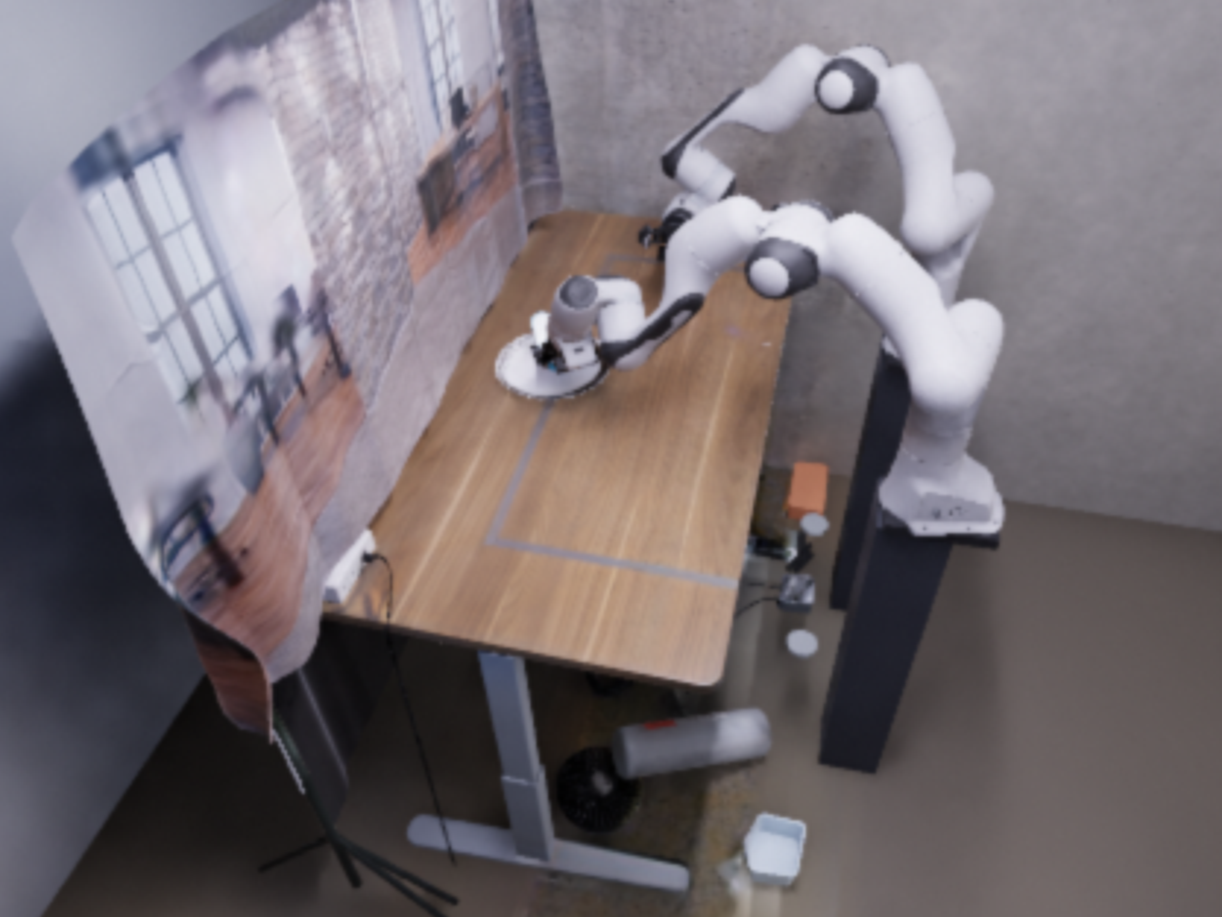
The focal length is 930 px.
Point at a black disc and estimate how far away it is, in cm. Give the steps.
Position in the image: (587, 789)
Opposite edges: (566, 759), (629, 822)
Span in the image = sqrt((629 - 566)**2 + (822 - 759)**2) = 89 px
Real span ~ 21.2 cm
Depth = focal length * real span / span in the image = 930 * 21.2 / 89 = 221.5 cm
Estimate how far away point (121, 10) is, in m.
1.916
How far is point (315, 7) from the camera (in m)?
1.307
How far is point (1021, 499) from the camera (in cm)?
296.8
